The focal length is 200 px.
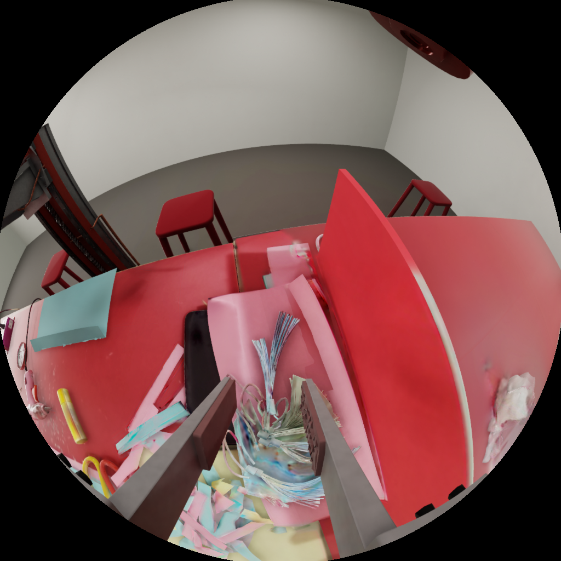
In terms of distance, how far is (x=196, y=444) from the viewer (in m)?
0.04

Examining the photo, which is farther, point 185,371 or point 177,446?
point 185,371

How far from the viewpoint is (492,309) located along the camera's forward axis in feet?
0.75

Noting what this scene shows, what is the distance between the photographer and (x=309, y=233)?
311 mm

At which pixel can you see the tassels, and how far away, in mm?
(271, 479), 119 mm

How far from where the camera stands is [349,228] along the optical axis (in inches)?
6.55

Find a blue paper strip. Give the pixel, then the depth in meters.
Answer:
(172, 410), 0.162 meters

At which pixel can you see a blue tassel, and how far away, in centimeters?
(265, 363), 18.7 centimeters

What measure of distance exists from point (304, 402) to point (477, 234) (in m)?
0.65

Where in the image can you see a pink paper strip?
(179, 352)

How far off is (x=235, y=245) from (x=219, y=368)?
18.4 cm

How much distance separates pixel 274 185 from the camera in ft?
5.52

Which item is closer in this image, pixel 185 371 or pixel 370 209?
pixel 370 209

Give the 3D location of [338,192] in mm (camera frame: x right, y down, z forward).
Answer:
(56, -85, 170)

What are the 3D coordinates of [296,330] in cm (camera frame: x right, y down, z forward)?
(1.9, 5.8, 22.1)

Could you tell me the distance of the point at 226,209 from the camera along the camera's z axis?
1.50 m

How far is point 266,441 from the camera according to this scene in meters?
0.14

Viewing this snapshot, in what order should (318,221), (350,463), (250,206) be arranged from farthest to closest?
(250,206), (318,221), (350,463)

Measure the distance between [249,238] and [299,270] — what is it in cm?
9.9

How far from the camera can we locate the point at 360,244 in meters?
0.15

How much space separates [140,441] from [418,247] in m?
0.53
